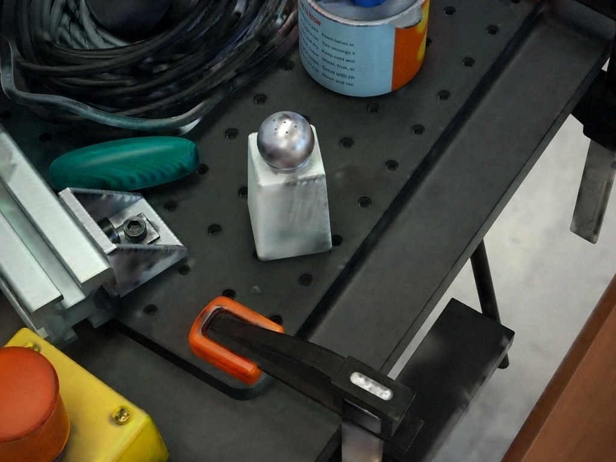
Input: What distance separates the white block seen at (274, 201) from the camera? No need to be exact. Don't use digits.
Output: fifty-six centimetres
Input: Which one's nearer, the coiled black cable seen at (113, 76) or pixel (269, 153)?
Output: pixel (269, 153)
Input: Depth check: which is nearer the camera, the teal cylinder seen at (67, 169) or pixel (112, 419)?
Output: pixel (112, 419)
